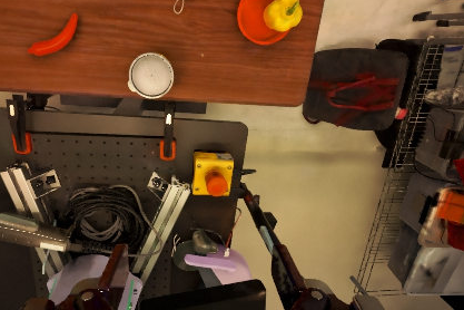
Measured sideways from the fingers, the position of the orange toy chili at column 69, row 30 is 191 millimetres left.
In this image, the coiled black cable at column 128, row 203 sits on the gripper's left.
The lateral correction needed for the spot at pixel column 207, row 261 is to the right.
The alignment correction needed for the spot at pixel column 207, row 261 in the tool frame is 22 millimetres right and 260 millimetres down.
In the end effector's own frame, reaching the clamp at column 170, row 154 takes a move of 50 millimetres left, 46 millimetres down and 361 millimetres forward.
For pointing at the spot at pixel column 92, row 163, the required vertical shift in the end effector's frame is down.
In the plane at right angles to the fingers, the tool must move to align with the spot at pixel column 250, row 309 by 74 millimetres right and 206 millimetres down.
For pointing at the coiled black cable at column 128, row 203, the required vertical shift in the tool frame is down.
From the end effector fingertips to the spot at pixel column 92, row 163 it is 419 millimetres.
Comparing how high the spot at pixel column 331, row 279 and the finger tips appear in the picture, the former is lower.
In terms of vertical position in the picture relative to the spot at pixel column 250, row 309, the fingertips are further up.
